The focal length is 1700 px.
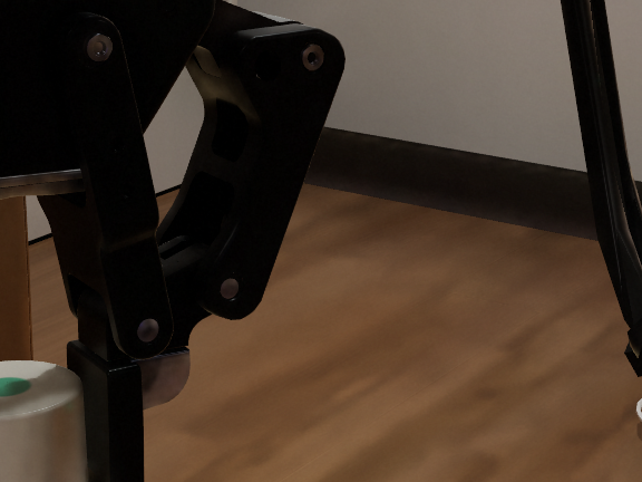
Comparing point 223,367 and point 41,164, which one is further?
point 223,367

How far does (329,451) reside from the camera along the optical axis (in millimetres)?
1901

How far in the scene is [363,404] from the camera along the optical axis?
2.025 m

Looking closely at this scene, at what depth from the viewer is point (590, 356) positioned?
217.8 cm

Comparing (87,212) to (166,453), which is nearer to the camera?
(87,212)

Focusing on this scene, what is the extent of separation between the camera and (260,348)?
86.19 inches

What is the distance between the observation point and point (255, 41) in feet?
1.059

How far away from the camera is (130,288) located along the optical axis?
321 millimetres

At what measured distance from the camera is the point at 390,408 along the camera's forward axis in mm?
2014

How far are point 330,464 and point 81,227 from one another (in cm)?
156.9

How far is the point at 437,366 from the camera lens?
2.140m

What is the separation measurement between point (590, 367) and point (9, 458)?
187.1 centimetres

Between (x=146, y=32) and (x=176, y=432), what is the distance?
65.20 inches

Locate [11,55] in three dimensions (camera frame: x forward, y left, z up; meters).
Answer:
(0.300, 0.055, 0.033)

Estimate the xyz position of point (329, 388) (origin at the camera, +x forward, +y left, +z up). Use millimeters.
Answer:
(2068, -10, -180)

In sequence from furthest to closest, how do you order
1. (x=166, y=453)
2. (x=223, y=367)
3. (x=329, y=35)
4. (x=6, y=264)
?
(x=223, y=367) → (x=166, y=453) → (x=6, y=264) → (x=329, y=35)

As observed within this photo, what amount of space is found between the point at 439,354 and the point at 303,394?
219mm

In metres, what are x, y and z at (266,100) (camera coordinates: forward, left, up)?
(0.327, 0.010, 0.027)

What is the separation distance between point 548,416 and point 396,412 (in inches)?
7.03

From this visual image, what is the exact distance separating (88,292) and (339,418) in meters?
1.660

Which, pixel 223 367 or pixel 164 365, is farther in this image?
pixel 223 367

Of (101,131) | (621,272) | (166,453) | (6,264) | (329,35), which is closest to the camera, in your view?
(621,272)

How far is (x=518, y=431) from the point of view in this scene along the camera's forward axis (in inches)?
77.12
